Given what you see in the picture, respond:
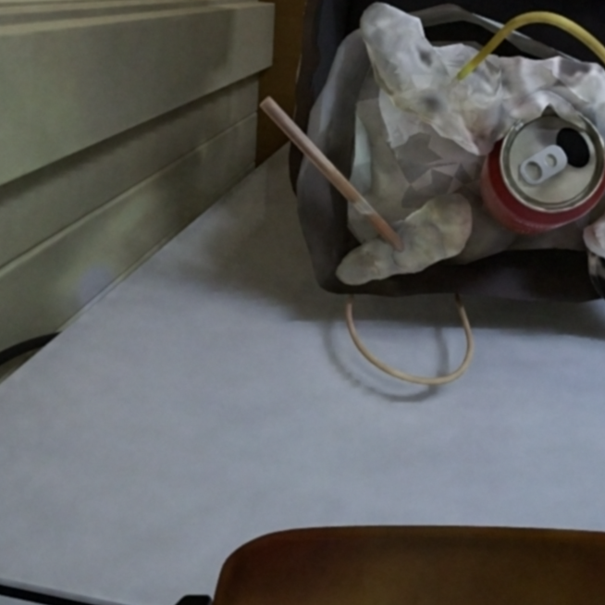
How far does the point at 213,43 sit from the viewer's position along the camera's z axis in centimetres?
77.1

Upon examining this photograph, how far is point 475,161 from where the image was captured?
441mm

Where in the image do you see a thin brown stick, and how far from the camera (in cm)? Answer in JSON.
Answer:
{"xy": [378, 222], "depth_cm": 39.0}

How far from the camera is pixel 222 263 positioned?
544 millimetres

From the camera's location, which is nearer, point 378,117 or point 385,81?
point 385,81

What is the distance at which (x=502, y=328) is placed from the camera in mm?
476

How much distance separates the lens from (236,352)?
1.391 ft

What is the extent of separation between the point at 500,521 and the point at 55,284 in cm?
39.9

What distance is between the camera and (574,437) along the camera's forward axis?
0.367 m

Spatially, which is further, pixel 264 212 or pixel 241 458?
pixel 264 212

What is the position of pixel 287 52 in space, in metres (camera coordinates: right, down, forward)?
(-0.022, -0.373, 1.023)

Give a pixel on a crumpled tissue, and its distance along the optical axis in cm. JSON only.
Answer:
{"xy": [446, 227], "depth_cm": 38.6}

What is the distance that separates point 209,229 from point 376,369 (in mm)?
250

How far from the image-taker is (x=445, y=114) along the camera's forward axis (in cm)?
33.6

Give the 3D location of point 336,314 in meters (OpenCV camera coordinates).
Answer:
(0.024, 0.008, 0.478)

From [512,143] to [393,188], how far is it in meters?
0.117

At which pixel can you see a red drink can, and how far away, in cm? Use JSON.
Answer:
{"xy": [529, 164], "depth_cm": 34.3}

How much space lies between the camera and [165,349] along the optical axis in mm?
423

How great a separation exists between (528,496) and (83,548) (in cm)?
19.7

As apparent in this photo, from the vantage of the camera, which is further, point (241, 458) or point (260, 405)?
point (260, 405)
